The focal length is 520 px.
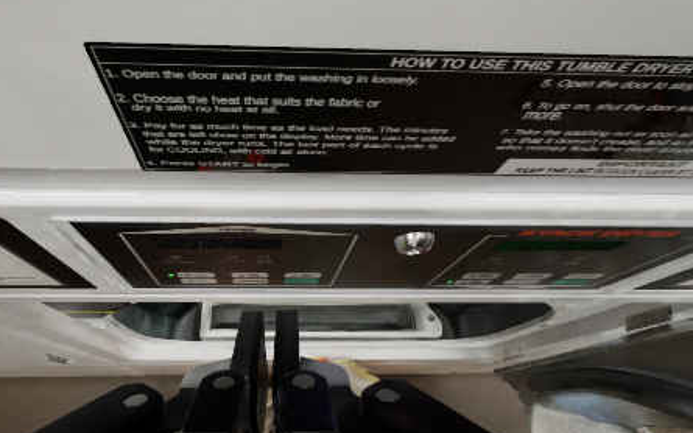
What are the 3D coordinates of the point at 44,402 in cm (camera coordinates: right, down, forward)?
(-70.3, 43.4, 113.5)

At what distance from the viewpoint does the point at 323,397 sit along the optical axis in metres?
0.114

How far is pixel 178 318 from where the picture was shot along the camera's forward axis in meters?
0.802

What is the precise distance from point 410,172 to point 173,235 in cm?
12.5

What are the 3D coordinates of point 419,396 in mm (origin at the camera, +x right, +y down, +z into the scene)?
(16, 40, 115)

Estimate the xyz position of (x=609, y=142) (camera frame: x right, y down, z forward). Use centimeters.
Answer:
(8.7, -2.4, 18.3)

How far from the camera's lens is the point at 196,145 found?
169 mm

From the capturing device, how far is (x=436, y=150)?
18.2 cm

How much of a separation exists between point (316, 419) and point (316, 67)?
8.6cm

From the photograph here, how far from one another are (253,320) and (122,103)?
0.241ft

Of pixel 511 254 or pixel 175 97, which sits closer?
pixel 175 97

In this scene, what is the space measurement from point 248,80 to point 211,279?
0.717 feet

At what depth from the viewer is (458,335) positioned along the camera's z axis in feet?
2.775

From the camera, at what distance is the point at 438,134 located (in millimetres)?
172

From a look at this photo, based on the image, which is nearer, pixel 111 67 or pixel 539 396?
pixel 111 67

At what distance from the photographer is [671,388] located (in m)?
0.556

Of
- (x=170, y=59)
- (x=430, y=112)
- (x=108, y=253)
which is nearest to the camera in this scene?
(x=170, y=59)

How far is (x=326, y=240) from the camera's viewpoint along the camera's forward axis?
268 mm

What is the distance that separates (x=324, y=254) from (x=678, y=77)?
18.3 centimetres

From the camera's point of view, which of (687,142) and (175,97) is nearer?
(175,97)

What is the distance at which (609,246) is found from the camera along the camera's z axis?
0.296m

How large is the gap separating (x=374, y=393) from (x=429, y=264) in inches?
8.12

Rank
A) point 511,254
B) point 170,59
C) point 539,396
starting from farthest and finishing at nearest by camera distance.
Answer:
point 539,396, point 511,254, point 170,59
